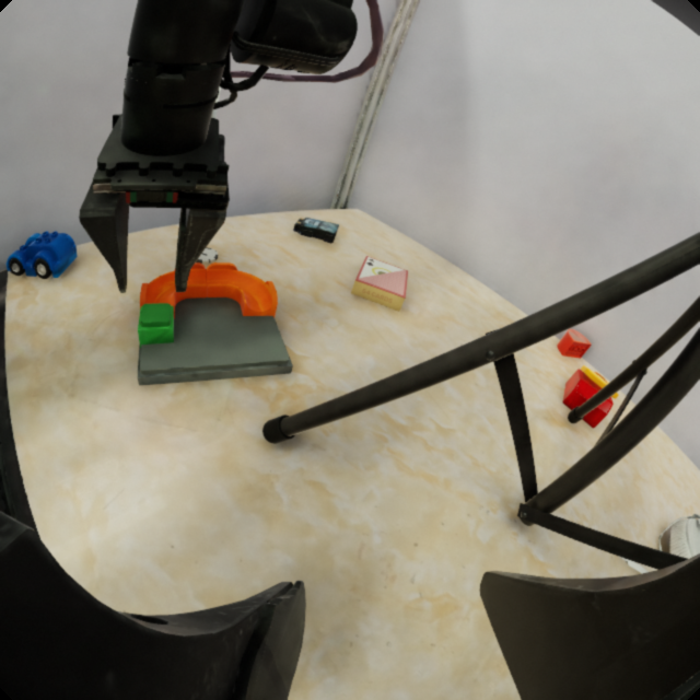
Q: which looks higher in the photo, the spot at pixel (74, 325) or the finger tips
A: the spot at pixel (74, 325)
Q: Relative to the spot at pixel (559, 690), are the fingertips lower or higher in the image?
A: higher
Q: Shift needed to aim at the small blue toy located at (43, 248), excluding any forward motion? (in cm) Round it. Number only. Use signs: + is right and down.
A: [-36, -15]
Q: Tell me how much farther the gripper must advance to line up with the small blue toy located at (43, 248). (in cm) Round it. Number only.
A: 20
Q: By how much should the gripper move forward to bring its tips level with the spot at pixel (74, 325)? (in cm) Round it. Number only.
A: 16
